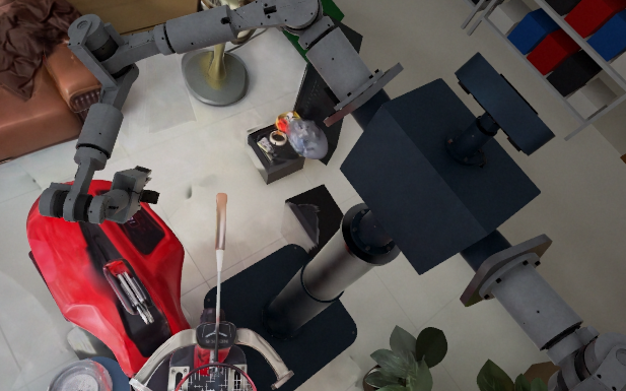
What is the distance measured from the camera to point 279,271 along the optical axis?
194.4cm

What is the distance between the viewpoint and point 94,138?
73.2 cm

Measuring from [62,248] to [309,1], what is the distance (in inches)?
35.51

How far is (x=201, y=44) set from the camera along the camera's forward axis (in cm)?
76.4

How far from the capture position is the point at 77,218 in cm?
69.3

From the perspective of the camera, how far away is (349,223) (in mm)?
1043

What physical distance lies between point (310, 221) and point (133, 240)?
34.68 inches

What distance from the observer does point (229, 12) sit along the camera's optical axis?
747 millimetres

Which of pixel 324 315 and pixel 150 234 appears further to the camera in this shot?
pixel 324 315

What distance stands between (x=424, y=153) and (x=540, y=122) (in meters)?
0.189

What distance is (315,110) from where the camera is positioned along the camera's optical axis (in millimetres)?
2508

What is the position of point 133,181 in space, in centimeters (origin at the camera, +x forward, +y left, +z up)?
(83.5, 34.8, 2.7)

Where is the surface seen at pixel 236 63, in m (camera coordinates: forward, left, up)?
(2.720, 0.479, 0.832)

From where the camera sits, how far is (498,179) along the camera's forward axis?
2.389 feet

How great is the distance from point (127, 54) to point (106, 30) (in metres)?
0.049

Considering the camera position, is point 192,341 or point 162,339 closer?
point 192,341

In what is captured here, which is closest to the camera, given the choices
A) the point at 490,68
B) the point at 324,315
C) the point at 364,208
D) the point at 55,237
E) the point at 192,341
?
the point at 490,68
